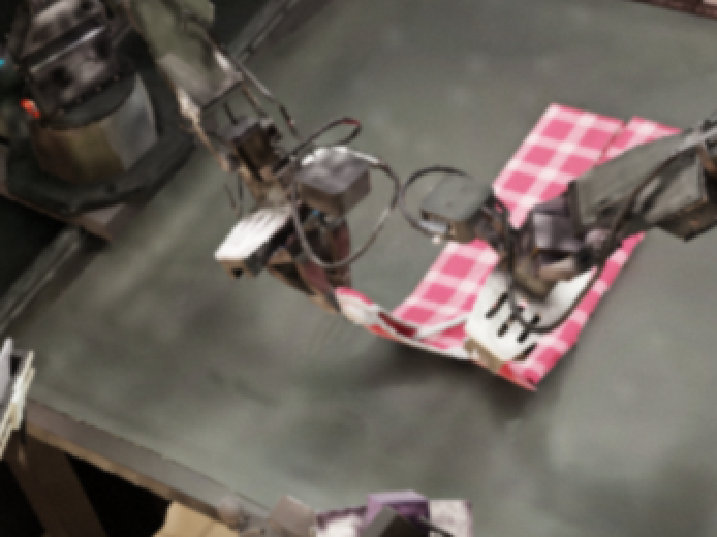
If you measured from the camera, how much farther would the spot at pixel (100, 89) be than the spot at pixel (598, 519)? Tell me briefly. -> Just about 31 centimeters.
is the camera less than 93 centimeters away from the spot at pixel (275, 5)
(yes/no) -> no
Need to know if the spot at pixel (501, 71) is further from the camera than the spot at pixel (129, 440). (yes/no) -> yes
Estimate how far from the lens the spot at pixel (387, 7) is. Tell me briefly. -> I'd estimate 191 centimeters.
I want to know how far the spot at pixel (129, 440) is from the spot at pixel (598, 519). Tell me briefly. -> Roughly 44 centimeters in a straight line.
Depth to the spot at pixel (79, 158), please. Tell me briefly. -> Maybe 171 centimeters.
